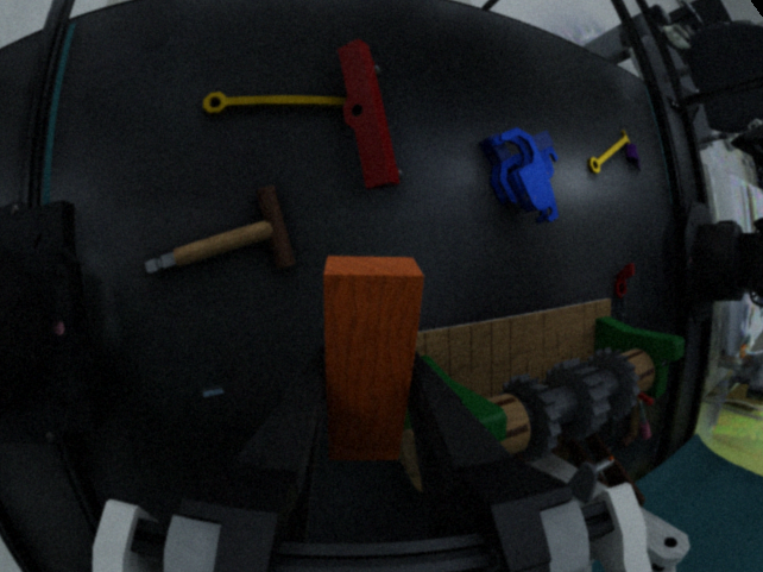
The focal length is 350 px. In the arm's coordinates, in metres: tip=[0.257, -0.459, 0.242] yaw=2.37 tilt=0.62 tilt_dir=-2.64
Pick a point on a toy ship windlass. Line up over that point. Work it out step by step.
Toy ship windlass: pixel (534, 421)
Going straight down, the gripper lands at: (317, 318)
Gap right in the picture ~ 0.131 m
Gap up in the picture ~ -0.062 m
Picture right, in the arm's axes = (cos(yaw), sin(yaw)) = (cos(2.37), sin(2.37)) = (-0.717, 0.697)
Picture up, in the arm's axes = (-sin(yaw), cos(yaw)) = (-0.697, -0.717)
Move = gap right * picture right + gap up * picture up = 0.131 * (-0.717, 0.697) + (-0.062) * (-0.697, -0.717) = (-0.051, 0.136) m
Target = tip + move = (0.257, -0.459) + (-0.051, 0.136) = (0.206, -0.323) m
Length of the move = sqrt((-0.051)**2 + 0.136**2) = 0.145 m
Lined up before the move (within 0.02 m)? 0.145 >= 0.02, so no
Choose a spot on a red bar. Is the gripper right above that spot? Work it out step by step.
Red bar: pixel (372, 119)
Going straight down, the gripper lands at: (317, 318)
Gap right in the picture ~ 0.038 m
Gap up in the picture ~ 0.156 m
Picture right, in the arm's axes = (cos(yaw), sin(yaw)) = (cos(2.37), sin(2.37)) = (-0.717, 0.697)
Picture up, in the arm's axes = (-sin(yaw), cos(yaw)) = (-0.697, -0.717)
Move = gap right * picture right + gap up * picture up = 0.038 * (-0.717, 0.697) + 0.156 * (-0.697, -0.717) = (-0.136, -0.085) m
Target = tip + move = (0.257, -0.459) + (-0.136, -0.085) = (0.121, -0.544) m
Length of the move = sqrt((-0.136)**2 + (-0.085)**2) = 0.160 m
Lined up (within 0.02 m)? 0.160 >= 0.02, so no
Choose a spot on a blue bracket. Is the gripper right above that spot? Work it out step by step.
Blue bracket: pixel (509, 162)
Going straight down, the gripper lands at: (317, 318)
Gap right in the picture ~ 0.180 m
Gap up in the picture ~ 0.145 m
Picture right, in the arm's axes = (cos(yaw), sin(yaw)) = (cos(2.37), sin(2.37)) = (-0.717, 0.697)
Picture up, in the arm's axes = (-sin(yaw), cos(yaw)) = (-0.697, -0.717)
Move = gap right * picture right + gap up * picture up = 0.180 * (-0.717, 0.697) + 0.145 * (-0.697, -0.717) = (-0.230, 0.021) m
Target = tip + move = (0.257, -0.459) + (-0.230, 0.021) = (0.027, -0.438) m
Length of the move = sqrt((-0.230)**2 + 0.021**2) = 0.231 m
Lined up (within 0.02 m)? 0.231 >= 0.02, so no
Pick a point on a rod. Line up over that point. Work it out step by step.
Rod: pixel (301, 102)
Going straight down, the gripper lands at: (317, 318)
Gap right in the picture ~ -0.016 m
Gap up in the picture ~ 0.181 m
Picture right, in the arm's axes = (cos(yaw), sin(yaw)) = (cos(2.37), sin(2.37)) = (-0.717, 0.697)
Picture up, in the arm's axes = (-sin(yaw), cos(yaw)) = (-0.697, -0.717)
Move = gap right * picture right + gap up * picture up = -0.016 * (-0.717, 0.697) + 0.181 * (-0.697, -0.717) = (-0.115, -0.141) m
Target = tip + move = (0.257, -0.459) + (-0.115, -0.141) = (0.142, -0.600) m
Length of the move = sqrt((-0.115)**2 + (-0.141)**2) = 0.182 m
Lined up before the move (within 0.02 m)? 0.182 >= 0.02, so no
